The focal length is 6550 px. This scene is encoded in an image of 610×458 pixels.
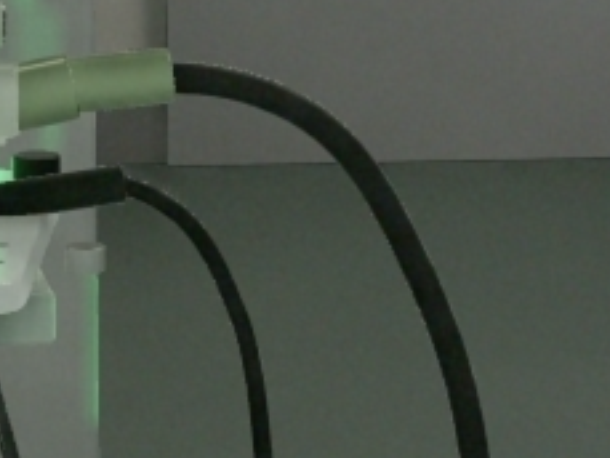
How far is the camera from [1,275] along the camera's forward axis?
186.9cm

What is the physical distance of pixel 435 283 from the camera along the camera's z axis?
1951 mm

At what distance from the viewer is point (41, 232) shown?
193.5 centimetres

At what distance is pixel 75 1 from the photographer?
215.3 cm
